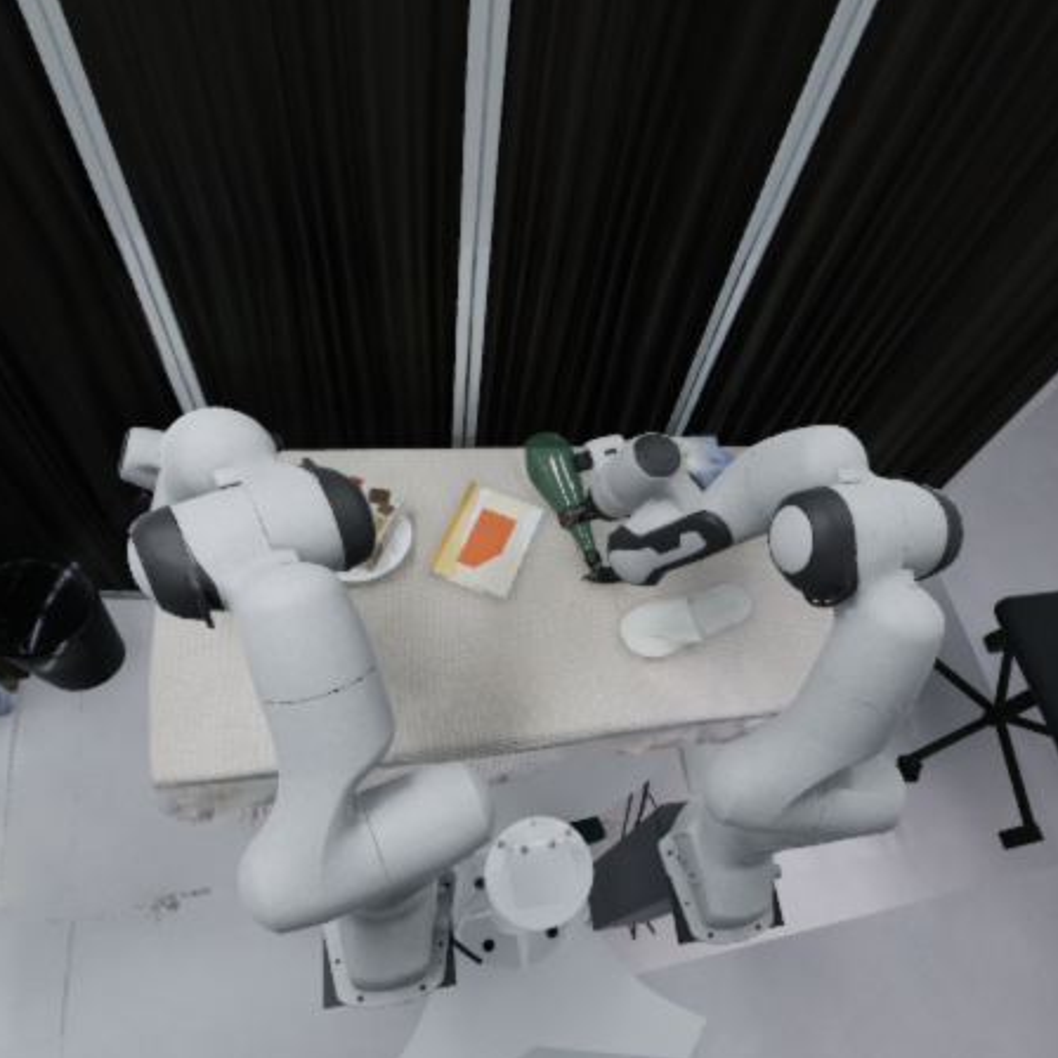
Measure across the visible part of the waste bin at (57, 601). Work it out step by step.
True span ≈ 24.6 cm
Edges: (23, 670), (79, 564)
Span in pixels = √((79 - 23)² + (670 - 564)²) = 120 px
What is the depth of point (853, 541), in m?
0.718
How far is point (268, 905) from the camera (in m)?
0.699
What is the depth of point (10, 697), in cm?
169.0
